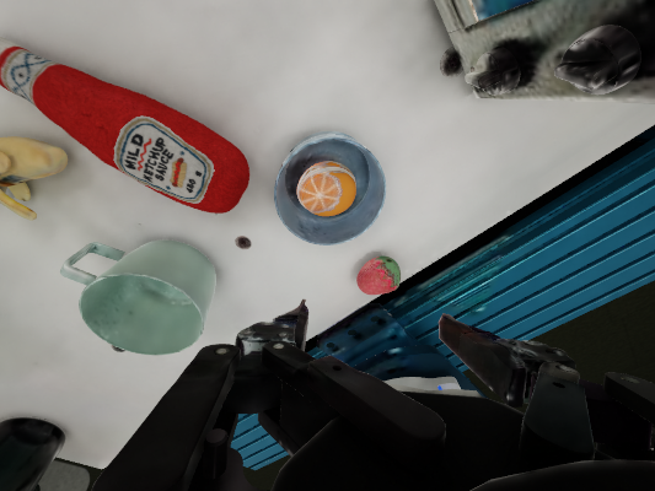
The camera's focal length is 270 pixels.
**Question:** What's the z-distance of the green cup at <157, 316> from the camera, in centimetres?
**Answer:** 35.7 centimetres

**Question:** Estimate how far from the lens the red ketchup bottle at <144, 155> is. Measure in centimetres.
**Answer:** 21.5 centimetres

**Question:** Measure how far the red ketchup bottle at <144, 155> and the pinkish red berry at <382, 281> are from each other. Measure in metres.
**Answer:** 0.286 metres

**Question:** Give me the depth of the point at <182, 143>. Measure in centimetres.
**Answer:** 22.0 centimetres

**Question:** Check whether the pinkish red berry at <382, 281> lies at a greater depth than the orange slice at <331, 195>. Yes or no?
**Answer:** yes

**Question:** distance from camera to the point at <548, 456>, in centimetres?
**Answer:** 5.3 centimetres

